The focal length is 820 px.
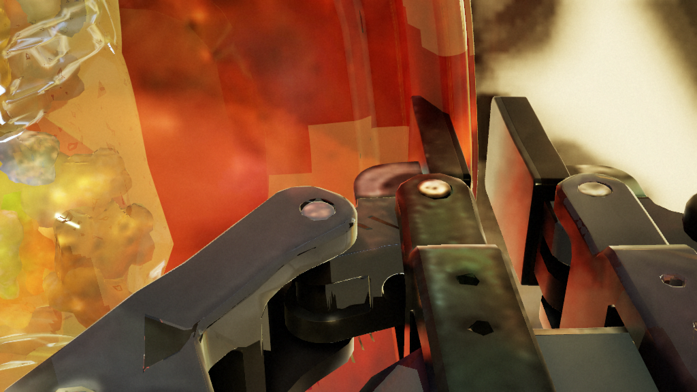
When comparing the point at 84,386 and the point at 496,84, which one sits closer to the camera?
the point at 84,386

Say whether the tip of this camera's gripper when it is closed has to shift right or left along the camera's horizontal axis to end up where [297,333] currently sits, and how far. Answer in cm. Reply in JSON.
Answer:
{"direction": "left", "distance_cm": 3.2}

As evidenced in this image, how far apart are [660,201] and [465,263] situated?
0.10 m

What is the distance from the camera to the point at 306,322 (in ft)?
0.41

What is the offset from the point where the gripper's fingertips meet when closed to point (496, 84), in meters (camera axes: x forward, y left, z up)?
(0.000, -0.007, 0.012)

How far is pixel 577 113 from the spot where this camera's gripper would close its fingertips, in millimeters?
26

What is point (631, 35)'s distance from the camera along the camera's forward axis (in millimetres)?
167

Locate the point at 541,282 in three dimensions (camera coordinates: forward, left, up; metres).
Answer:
(0.139, -0.032, -0.015)

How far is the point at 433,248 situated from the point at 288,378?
0.03 meters

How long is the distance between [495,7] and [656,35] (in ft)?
0.11

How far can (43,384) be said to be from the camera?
89mm

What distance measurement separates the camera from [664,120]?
0.580 feet

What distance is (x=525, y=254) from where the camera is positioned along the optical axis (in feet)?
0.47

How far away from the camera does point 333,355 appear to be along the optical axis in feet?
0.42

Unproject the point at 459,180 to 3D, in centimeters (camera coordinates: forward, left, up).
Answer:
(12.9, -1.7, 0.2)

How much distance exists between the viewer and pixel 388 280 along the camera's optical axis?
0.13 m

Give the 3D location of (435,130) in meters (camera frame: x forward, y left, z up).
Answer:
(0.150, -0.016, 0.012)

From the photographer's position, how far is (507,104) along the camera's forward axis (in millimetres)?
162

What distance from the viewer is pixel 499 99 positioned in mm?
164

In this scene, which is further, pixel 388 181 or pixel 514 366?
pixel 388 181

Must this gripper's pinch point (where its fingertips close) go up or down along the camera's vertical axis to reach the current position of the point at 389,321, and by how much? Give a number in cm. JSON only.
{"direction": "down", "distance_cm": 3.1}

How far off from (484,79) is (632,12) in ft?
0.10

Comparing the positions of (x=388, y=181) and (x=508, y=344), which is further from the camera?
(x=388, y=181)

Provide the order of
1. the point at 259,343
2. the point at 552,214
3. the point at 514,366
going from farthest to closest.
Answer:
the point at 552,214
the point at 259,343
the point at 514,366

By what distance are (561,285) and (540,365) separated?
4.9 centimetres

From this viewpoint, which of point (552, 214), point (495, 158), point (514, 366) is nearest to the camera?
point (514, 366)
